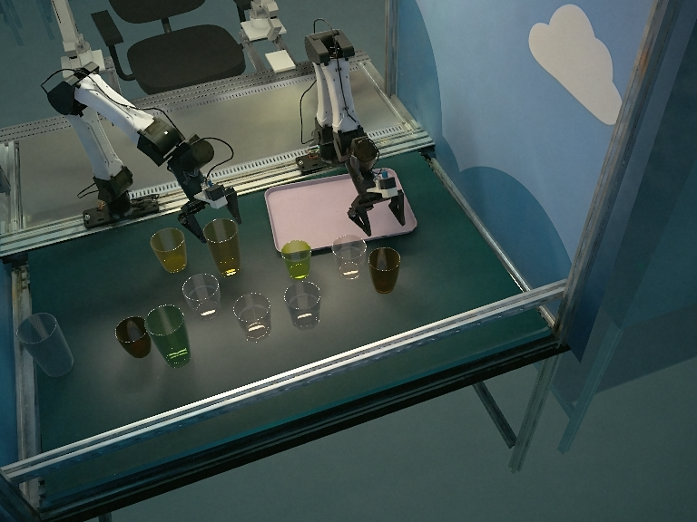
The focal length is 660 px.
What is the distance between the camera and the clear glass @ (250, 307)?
Around 1.53 metres.
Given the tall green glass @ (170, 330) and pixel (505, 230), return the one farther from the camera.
Pixel (505, 230).
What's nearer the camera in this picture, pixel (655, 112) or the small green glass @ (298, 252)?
Pixel (655, 112).
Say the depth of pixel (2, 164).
Around 2.00 metres.
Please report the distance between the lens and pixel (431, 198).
Around 1.84 metres.
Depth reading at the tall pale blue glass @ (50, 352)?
Around 1.41 metres.
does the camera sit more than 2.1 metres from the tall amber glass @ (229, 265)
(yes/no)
No.
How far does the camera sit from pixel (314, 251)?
Around 1.72 metres.
